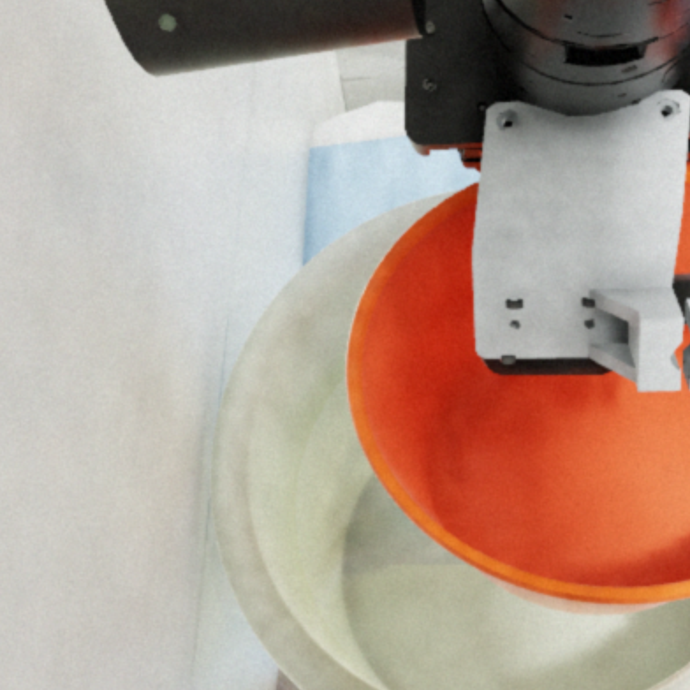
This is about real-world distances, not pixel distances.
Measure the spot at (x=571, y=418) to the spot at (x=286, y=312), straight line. 5.2 in.
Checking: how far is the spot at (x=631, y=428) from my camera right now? 14.5 in.
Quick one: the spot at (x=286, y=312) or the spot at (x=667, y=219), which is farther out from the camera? The spot at (x=286, y=312).
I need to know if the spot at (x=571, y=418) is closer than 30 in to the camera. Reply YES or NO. YES.
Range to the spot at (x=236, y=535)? 15.1 in.
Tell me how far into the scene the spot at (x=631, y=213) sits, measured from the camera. 10.1 in.
